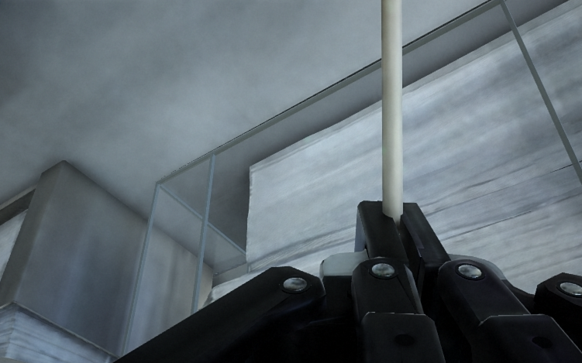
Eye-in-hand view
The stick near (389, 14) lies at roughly 17 cm from the camera.
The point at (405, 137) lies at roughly 35 cm from the camera.
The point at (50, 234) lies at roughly 39 cm from the camera.
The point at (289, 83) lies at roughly 38 cm from the camera.
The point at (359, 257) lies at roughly 14 cm from the camera.
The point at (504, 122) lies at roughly 31 cm from the camera.
